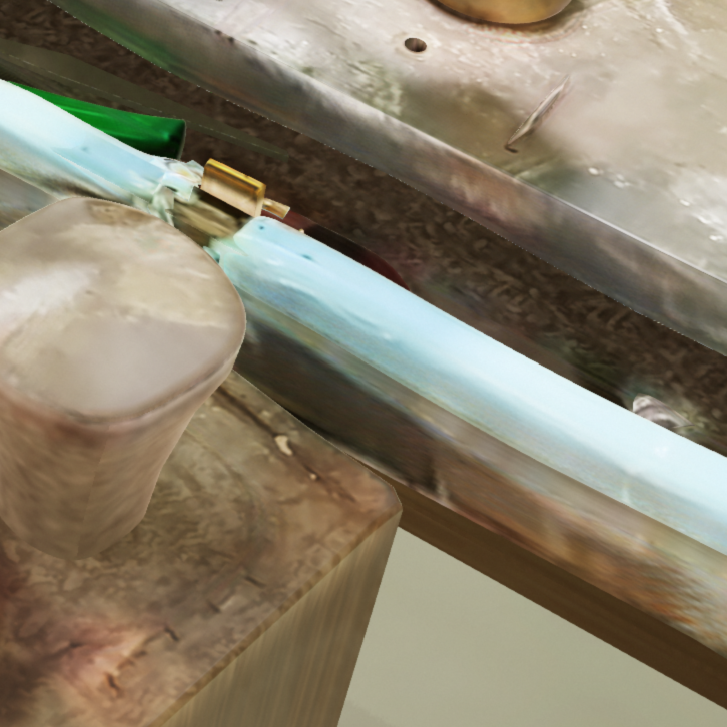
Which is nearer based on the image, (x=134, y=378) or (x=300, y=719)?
(x=134, y=378)

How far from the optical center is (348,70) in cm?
71.8

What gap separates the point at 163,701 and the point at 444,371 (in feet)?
0.455

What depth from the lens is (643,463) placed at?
65.9cm

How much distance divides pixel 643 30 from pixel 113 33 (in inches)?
7.15

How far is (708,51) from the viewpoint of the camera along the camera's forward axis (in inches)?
29.95

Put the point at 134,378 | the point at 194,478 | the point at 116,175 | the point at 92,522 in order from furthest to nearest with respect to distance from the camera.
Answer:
the point at 116,175 → the point at 194,478 → the point at 92,522 → the point at 134,378

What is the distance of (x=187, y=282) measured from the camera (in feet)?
1.959

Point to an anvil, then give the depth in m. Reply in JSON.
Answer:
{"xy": [109, 299], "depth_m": 0.585}

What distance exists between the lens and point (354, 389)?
2.295ft

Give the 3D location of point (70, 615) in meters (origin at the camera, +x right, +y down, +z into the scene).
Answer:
(-0.082, 0.071, 0.618)

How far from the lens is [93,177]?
704 millimetres

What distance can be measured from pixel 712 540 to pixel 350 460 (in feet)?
0.363

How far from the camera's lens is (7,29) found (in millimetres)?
831

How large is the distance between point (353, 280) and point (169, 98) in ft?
0.545

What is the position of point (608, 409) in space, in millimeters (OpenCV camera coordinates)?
(74, 14, 671)

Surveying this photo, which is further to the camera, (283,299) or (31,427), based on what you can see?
(283,299)

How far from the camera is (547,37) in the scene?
29.53 inches
